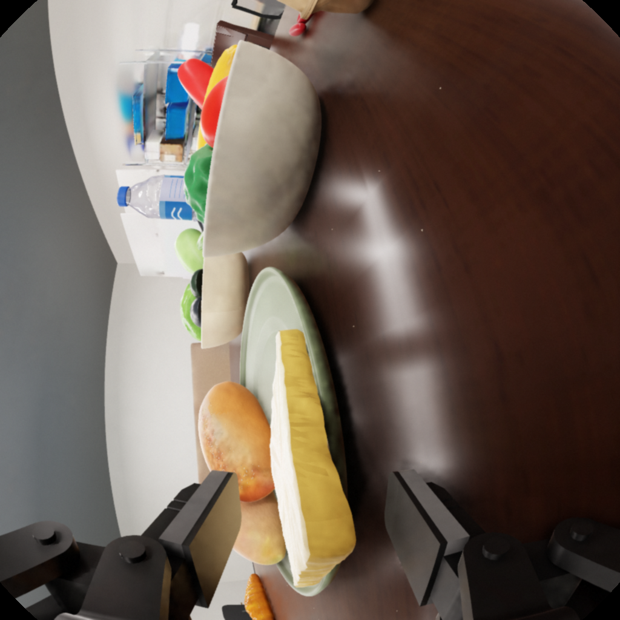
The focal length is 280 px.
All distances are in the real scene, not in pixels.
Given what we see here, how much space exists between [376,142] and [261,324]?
0.635 feet

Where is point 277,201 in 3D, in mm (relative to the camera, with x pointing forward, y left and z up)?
(152, 18, 61)

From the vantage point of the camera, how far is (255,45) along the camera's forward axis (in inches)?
4.64

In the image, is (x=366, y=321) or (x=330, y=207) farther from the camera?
(x=330, y=207)

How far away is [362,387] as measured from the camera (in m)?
0.114

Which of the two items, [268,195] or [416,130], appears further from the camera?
[268,195]

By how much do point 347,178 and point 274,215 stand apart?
51mm

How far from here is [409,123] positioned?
84mm

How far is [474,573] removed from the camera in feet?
0.084

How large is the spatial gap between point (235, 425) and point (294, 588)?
14.7cm

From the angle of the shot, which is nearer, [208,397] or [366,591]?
[366,591]

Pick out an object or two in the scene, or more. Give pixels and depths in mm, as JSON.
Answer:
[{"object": "white bowl", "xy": [268, 172], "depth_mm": 134}, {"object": "white bread slice", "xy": [304, 453], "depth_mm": 79}, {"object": "orange croissant", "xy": [252, 599], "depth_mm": 325}]

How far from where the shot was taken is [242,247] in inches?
7.13

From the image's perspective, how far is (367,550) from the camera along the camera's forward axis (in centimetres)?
9.6

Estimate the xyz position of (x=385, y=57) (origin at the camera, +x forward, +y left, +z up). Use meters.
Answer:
(0.091, -0.035, 0.116)

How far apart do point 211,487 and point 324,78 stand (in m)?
0.237

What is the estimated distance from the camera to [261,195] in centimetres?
14.2

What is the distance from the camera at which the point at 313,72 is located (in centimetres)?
17.8
